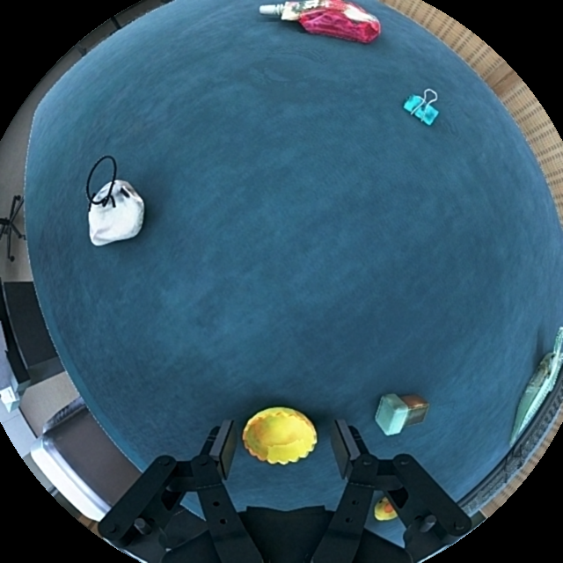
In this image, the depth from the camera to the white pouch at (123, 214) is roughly 0.108 m.
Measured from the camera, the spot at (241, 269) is 0.126 m away.
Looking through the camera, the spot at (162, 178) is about 0.124 m away.
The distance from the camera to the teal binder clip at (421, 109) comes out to 0.116 m.
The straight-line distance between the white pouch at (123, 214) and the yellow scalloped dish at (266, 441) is 0.177 m.
